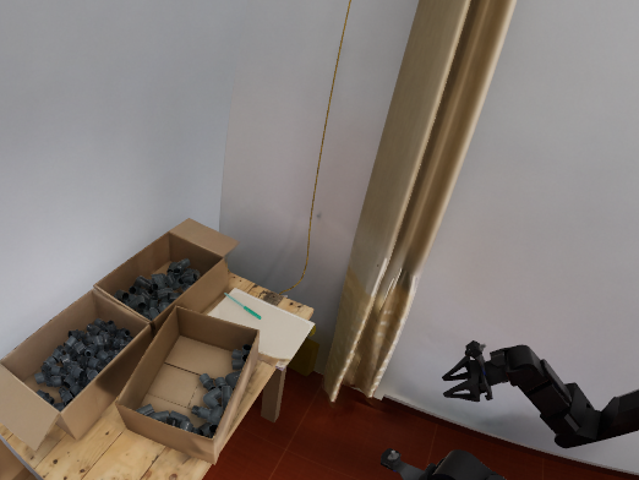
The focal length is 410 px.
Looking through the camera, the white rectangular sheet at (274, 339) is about 43.3 inches away.
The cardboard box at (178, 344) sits 39.9 inches from the camera.
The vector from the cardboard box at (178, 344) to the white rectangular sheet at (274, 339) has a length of 10.3 inches.
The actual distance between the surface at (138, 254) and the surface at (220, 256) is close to 9.7 inches.
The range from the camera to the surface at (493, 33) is 30.6 inches.
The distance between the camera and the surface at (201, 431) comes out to 32.0 inches.
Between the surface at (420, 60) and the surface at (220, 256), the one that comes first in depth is the surface at (420, 60).
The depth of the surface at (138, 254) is 44.3 inches.
